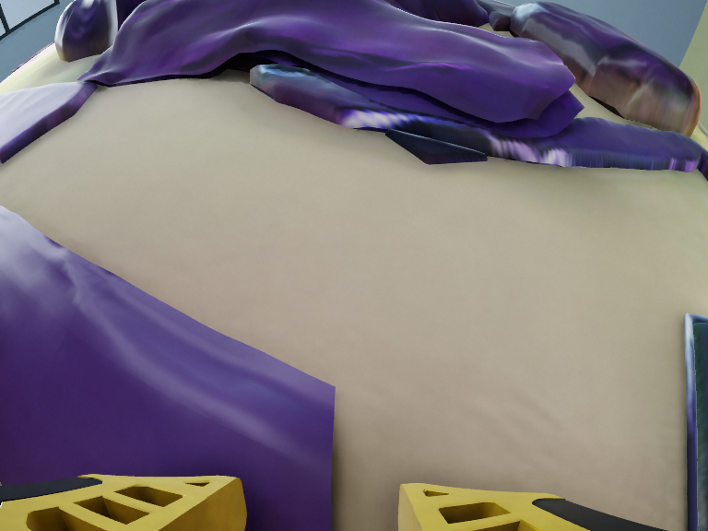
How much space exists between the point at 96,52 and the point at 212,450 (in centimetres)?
51.2

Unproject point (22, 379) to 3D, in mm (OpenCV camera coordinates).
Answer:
(-135, 47, 85)

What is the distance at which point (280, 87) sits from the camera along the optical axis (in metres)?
0.175

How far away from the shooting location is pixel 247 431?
0.082 meters

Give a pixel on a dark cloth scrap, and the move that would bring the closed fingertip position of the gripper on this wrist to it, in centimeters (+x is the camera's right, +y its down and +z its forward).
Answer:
(424,147), offset (4.2, -11.3, 8.6)

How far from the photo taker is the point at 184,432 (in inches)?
3.16

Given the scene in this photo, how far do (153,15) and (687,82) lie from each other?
0.511m

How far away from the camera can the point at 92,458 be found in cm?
7.4

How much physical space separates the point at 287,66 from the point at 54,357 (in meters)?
0.203

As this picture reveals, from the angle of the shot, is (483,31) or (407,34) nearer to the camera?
(407,34)

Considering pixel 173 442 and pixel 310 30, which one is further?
pixel 310 30

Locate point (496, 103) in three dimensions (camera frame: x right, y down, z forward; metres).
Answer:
(0.073, -0.083, 0.149)

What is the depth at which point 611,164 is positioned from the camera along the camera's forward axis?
0.528 feet

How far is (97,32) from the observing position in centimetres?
27.8

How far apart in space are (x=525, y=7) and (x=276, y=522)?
0.463m

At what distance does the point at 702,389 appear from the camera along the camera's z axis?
0.080 meters

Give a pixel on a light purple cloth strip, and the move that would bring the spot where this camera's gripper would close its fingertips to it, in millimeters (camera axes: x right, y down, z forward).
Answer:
(26, 123), offset (-296, -188, 120)

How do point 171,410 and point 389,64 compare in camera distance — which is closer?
point 171,410

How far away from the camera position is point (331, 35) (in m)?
0.178
